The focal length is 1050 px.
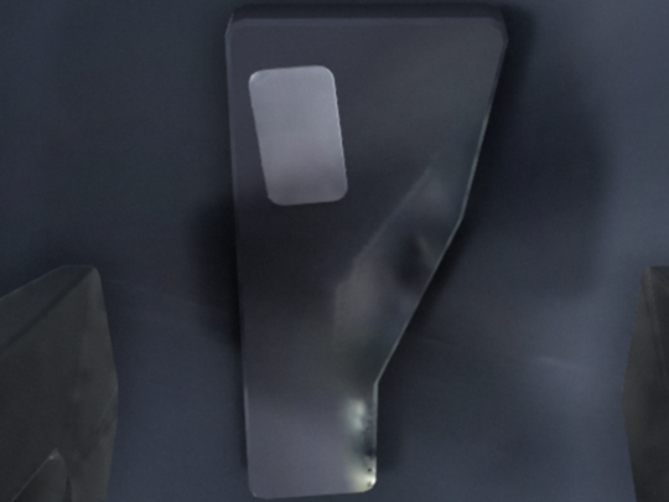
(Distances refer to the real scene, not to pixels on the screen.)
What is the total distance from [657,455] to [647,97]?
0.091ft

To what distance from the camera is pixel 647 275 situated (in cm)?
7.9

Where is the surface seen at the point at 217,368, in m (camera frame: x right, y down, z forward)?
(-0.011, 0.011, 0.099)

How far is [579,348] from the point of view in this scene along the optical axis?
0.10 meters

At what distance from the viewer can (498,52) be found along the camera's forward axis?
77mm

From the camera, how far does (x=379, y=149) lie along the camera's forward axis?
82mm

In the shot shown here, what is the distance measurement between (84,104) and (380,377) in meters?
0.04

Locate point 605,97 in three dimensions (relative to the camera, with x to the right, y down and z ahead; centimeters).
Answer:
(2.1, -1.2, 8.3)

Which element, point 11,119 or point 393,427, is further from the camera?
point 393,427

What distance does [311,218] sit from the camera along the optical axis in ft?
0.28

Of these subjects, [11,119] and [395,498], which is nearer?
[11,119]

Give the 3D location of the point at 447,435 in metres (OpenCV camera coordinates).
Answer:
(0.011, 0.018, 0.104)

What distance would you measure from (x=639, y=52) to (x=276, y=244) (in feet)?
0.11

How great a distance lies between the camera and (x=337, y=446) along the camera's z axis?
3.94 inches

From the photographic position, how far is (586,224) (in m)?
0.09

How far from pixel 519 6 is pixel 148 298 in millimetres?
41

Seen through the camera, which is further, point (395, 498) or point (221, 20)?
point (395, 498)

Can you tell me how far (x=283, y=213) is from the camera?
0.09 m

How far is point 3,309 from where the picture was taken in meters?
0.07

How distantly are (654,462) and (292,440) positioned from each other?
0.04m

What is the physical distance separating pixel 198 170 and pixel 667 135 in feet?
0.13
